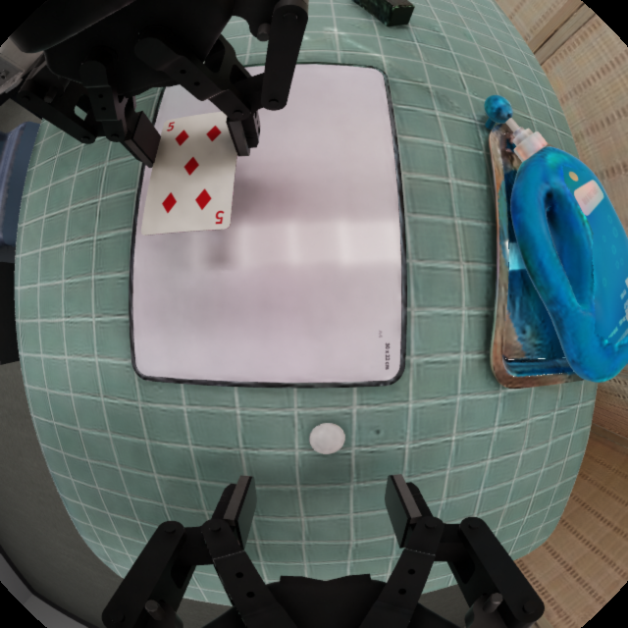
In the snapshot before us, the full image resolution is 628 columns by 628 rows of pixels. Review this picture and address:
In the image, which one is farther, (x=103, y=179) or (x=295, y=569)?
(x=295, y=569)

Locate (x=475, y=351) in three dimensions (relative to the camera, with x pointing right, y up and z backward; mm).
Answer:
(141, -33, -219)

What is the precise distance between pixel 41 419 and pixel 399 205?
0.447 meters

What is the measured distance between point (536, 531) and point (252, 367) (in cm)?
46.4

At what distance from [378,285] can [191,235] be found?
0.150 metres

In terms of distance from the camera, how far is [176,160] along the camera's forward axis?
0.472ft

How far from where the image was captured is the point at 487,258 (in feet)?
0.708

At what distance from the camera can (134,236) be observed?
20.2 centimetres

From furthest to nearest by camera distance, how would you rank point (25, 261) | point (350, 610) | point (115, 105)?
point (25, 261)
point (115, 105)
point (350, 610)

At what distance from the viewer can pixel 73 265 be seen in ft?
0.676

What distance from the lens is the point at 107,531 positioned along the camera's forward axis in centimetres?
21.8

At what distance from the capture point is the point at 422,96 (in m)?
0.208

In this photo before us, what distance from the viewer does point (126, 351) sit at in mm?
211

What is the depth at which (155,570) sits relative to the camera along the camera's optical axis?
58 millimetres

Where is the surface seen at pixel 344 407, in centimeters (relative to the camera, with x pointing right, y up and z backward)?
(2.5, -7.5, -21.8)

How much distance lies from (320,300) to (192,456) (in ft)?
0.584

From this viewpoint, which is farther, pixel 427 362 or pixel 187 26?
pixel 427 362

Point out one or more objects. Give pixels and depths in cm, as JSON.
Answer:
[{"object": "blue detergent bottle", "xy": [566, 199], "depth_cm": 15.7}, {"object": "round white disc", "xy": [324, 434], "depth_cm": 21.1}, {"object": "playing card", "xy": [192, 149], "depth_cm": 14.4}]
